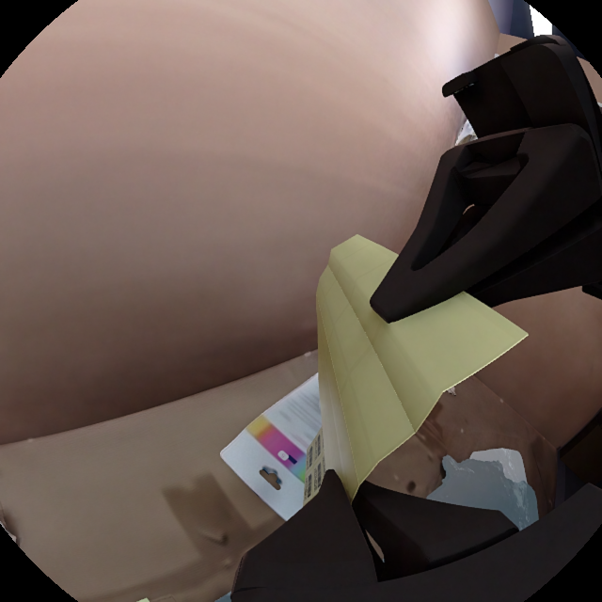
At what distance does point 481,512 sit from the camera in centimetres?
2.8

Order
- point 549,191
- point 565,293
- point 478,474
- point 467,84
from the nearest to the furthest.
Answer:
1. point 549,191
2. point 467,84
3. point 478,474
4. point 565,293

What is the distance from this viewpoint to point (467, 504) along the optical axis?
222 mm

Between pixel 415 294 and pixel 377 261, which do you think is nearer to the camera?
pixel 415 294

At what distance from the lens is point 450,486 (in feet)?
0.813

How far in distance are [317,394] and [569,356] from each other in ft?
1.821

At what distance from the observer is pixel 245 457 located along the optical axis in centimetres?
25.2

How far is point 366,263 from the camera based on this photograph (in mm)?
105

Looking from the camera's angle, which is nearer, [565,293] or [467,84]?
[467,84]

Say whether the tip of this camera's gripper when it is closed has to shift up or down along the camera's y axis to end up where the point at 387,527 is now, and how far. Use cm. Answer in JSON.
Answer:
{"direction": "up", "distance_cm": 3.1}

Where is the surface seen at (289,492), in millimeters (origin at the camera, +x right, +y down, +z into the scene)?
(-13, 210, 228)

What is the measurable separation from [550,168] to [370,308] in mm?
66

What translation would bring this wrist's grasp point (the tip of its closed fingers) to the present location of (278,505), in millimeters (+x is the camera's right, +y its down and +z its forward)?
(-38, 141, 123)

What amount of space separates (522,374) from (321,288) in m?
0.588

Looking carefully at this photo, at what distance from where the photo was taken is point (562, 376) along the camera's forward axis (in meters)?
0.339

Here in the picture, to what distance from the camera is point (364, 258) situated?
11.2cm

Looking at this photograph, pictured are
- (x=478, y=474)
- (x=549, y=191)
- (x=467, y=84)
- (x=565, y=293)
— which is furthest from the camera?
(x=565, y=293)

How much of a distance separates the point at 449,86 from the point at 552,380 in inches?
25.05

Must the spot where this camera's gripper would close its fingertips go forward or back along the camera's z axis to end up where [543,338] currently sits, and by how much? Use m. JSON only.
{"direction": "forward", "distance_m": 0.289}

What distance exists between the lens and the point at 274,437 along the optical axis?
286mm

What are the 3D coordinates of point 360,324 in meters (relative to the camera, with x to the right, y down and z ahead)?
(0.020, 0.008, 0.084)

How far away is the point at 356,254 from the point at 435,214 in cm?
5.3

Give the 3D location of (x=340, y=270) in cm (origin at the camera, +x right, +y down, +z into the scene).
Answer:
(2.0, -1.5, 12.4)

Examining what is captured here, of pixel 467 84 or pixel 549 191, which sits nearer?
pixel 549 191

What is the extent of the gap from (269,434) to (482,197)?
0.315 meters

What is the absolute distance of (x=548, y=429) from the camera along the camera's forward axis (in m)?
0.355

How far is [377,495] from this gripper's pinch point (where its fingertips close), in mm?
46
